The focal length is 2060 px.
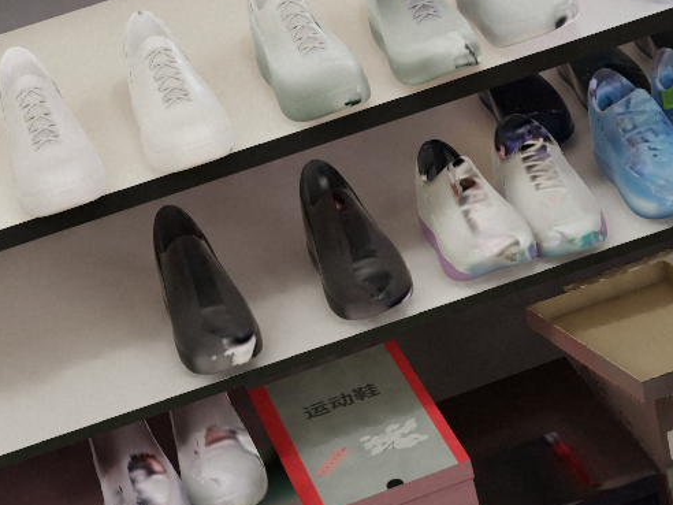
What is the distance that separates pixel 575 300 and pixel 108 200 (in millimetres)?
742

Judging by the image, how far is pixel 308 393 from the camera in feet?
9.489

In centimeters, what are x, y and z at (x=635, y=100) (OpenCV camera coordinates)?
(39.8, -20.2, 272.7)

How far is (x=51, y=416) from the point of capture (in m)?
2.603

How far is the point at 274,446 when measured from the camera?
2800mm

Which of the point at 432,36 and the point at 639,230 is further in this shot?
the point at 639,230

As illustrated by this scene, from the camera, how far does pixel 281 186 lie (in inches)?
117.93

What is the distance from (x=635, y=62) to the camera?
308.8 centimetres

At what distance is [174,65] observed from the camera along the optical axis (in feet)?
8.092

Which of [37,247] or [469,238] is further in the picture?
[37,247]

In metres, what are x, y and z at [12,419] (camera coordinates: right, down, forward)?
(-0.409, 0.211, 2.618)

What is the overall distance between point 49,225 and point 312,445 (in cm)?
55.4

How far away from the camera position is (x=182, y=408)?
8.812ft

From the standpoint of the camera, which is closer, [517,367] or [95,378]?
[95,378]

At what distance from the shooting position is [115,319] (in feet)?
9.102

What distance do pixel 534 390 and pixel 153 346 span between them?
60.7 cm

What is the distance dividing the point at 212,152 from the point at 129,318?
1.512 ft
